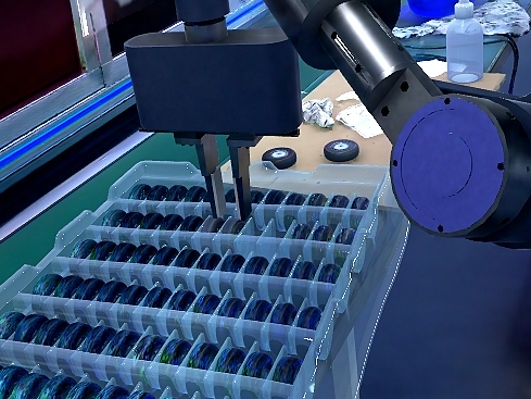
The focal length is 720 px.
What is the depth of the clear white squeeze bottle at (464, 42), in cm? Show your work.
Physical size ≈ 9.3 cm
Edges: (464, 19), (464, 83)
Size in pixels = 83 - 19 = 64 px
Distance from the camera = focal length × physical size / size in pixels = 720 × 9.3 / 64 = 104.6 cm
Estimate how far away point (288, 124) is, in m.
0.62
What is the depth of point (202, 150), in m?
0.67
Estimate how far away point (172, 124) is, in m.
0.67
